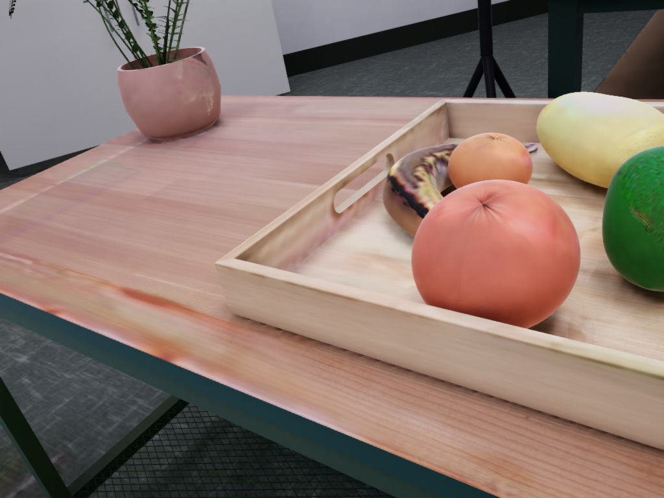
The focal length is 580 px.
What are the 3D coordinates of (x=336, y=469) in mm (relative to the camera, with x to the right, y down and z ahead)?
(2, 105, 278)

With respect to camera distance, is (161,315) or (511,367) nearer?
(511,367)

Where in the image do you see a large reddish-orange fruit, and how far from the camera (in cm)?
(467, 255), 24.6 cm

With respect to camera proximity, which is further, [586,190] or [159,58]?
[159,58]

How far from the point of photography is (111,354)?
370mm

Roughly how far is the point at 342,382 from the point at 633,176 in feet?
0.560

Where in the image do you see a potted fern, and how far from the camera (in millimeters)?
(179, 107), 661 millimeters

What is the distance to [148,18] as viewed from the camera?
0.637m

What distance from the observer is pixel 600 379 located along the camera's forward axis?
0.710 ft

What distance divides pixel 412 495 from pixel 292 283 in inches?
4.46

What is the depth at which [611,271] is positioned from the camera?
312 millimetres

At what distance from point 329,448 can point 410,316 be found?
74 millimetres

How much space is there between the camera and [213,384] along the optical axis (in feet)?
0.990

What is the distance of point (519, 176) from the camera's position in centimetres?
38.0

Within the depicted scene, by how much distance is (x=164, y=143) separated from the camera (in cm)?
68.3

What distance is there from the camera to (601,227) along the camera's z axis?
1.152ft

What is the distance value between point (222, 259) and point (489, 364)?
0.160 m

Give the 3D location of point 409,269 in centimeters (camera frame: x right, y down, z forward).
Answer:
(4.6, 1.2, 34.9)

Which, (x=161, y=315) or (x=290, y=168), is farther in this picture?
(x=290, y=168)
